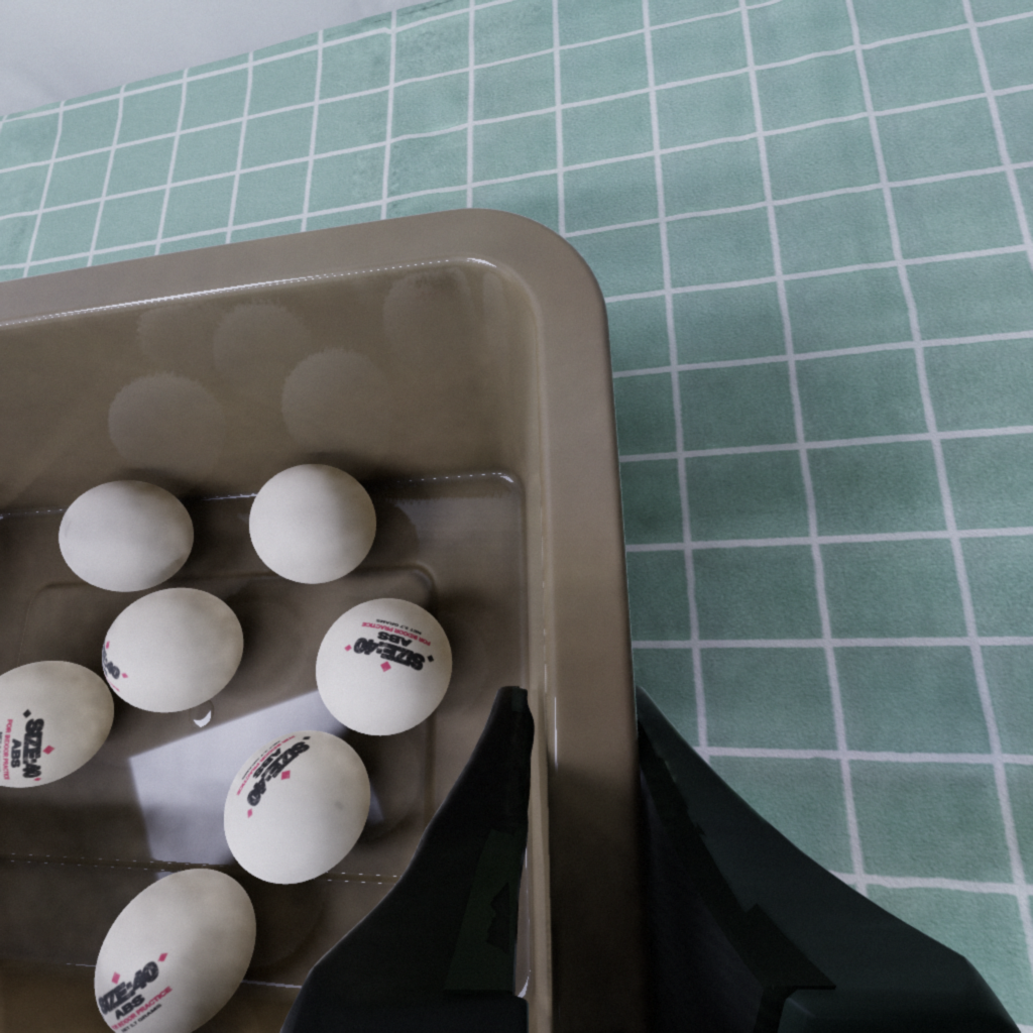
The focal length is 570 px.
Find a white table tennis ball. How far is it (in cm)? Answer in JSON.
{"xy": [313, 540], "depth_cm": 17.4}
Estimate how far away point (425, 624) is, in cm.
16.7
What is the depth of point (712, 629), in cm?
22.4
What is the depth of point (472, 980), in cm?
5.1
